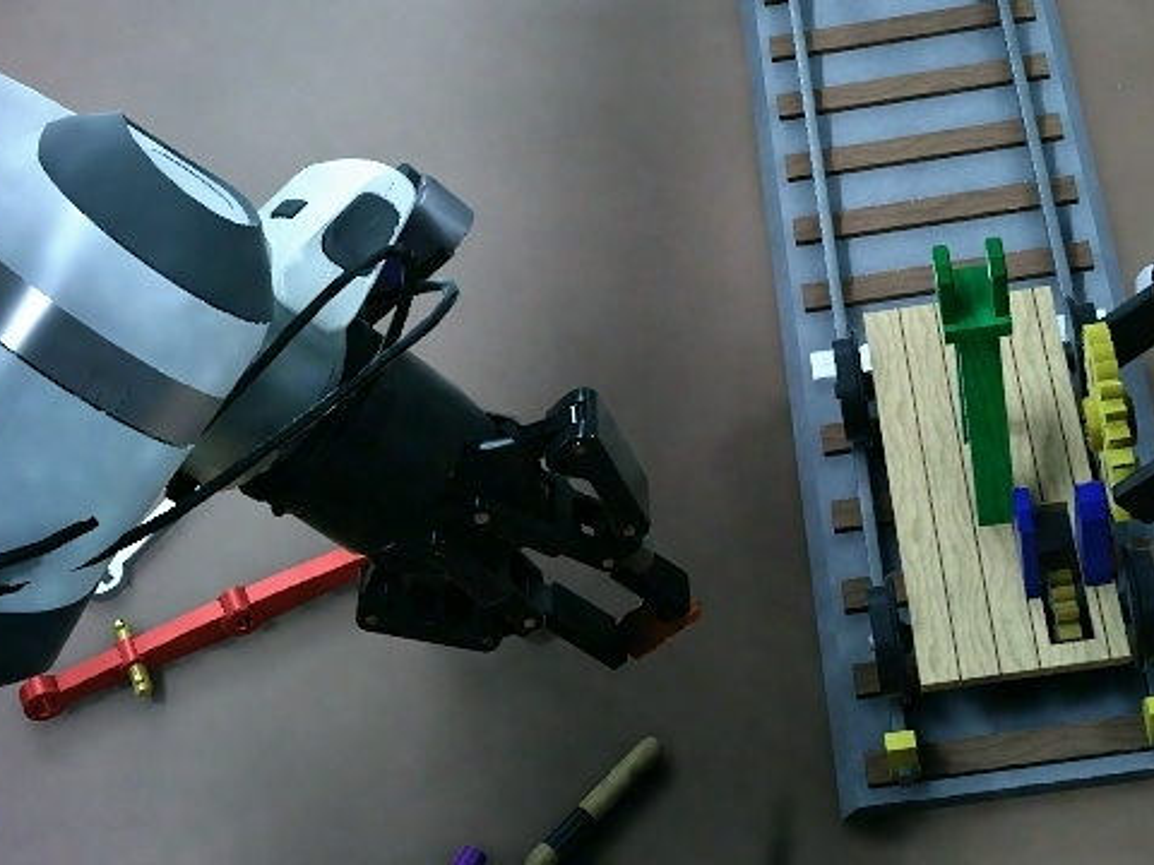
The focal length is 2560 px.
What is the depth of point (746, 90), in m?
1.340
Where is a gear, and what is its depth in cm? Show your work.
Pixel: (1114, 414)
Edges: (1093, 324), (1126, 520)
Apparent size = sqrt((1126 - 1093)^2 + (520 - 324)^2) = 199 px
True size ≈ 7.5 cm
Depth = focal length * true size / apparent size = 2560 * 7.5 / 199 = 96.5 cm
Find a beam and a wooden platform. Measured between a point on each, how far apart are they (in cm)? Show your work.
Beam: at (239, 621), depth ≈ 116.6 cm
Wooden platform: at (955, 520), depth ≈ 107.2 cm
Difference in the image plane ≈ 31.9 cm
Depth difference = 116.6 - 107.2 = 9.4 cm
Straight-line distance = sqrt(difference in the image plane^2 + depth difference^2) = sqrt(31.9^2 + 9.4^2) = 33.3 cm
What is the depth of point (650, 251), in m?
1.279
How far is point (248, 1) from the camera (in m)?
1.448
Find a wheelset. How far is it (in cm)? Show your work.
Pixel: (1135, 589)
Edges: (1131, 550), (1150, 660)
Apparent size = sqrt((1150 - 1131)^2 + (660 - 550)^2) = 112 px
True size ≈ 4.5 cm
Depth = focal length * true size / apparent size = 2560 * 4.5 / 112 = 102.9 cm
